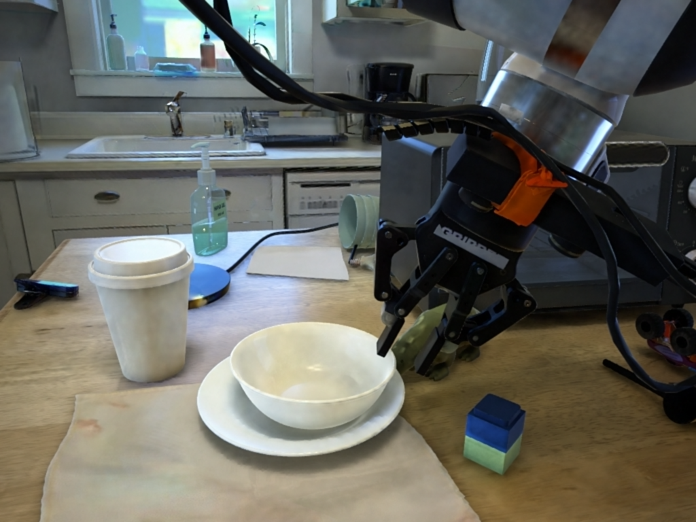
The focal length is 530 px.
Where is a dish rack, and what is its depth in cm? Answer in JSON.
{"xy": [280, 130], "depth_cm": 205.9}
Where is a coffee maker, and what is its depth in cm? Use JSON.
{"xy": [382, 76], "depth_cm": 211.7}
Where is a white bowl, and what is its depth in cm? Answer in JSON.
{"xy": [279, 380], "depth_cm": 48.0}
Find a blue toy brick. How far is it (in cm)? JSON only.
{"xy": [484, 423], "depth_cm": 38.5}
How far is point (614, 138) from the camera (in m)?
0.658
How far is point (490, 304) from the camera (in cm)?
58.7
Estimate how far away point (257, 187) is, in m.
1.833
